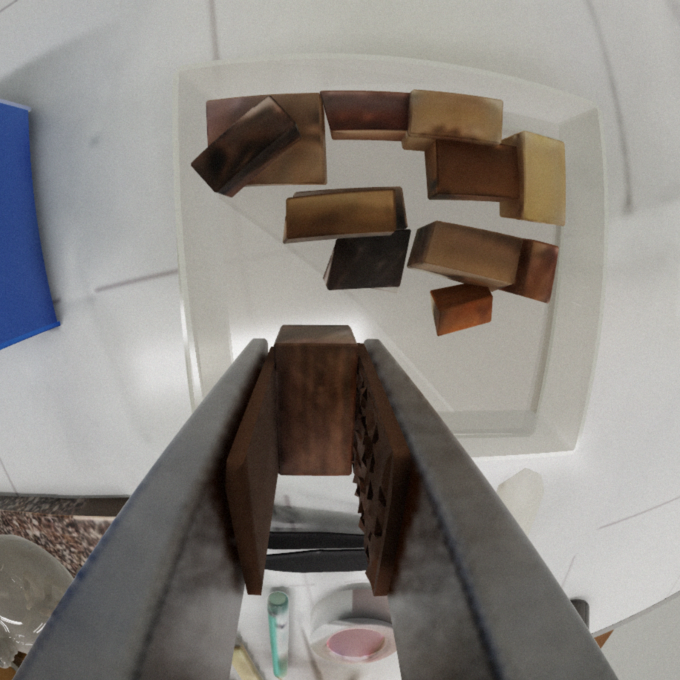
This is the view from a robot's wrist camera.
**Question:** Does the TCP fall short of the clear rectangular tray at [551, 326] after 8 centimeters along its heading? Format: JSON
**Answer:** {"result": false}

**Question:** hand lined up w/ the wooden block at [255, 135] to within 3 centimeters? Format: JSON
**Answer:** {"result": false}

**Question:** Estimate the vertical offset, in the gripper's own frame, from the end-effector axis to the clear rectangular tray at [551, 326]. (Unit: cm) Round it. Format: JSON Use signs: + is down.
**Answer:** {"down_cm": -1}

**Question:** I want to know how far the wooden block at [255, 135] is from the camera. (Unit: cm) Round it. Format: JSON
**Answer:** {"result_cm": 8}

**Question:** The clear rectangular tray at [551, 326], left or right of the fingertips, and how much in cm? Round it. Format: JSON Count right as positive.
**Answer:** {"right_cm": 9}

